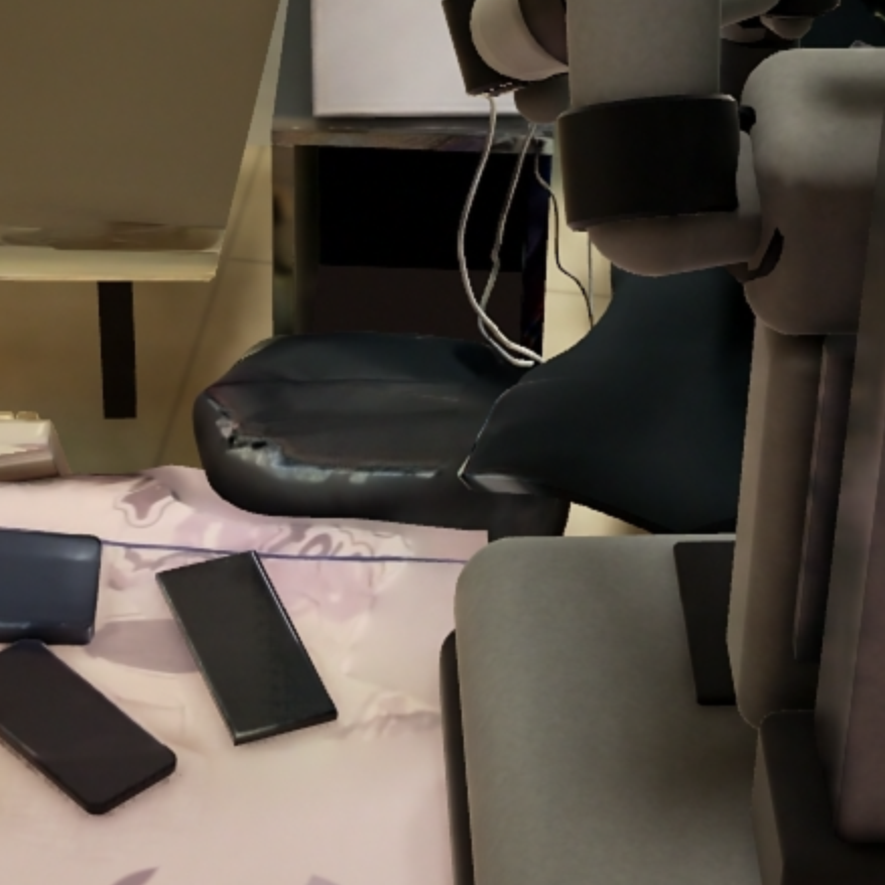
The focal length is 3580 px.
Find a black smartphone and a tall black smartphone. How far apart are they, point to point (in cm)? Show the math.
Black smartphone: at (99, 775), depth ~ 237.2 cm
Tall black smartphone: at (200, 597), depth ~ 249.7 cm
Offset across the image ~ 12.7 cm
Depth offset = 249.7 - 237.2 = 12.5 cm
Total distance = sqrt(offset across the image**2 + depth offset**2) = sqrt(12.7**2 + 12.5**2) = 17.8 cm
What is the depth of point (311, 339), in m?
2.602
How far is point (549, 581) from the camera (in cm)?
225.0
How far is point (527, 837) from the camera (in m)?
2.073
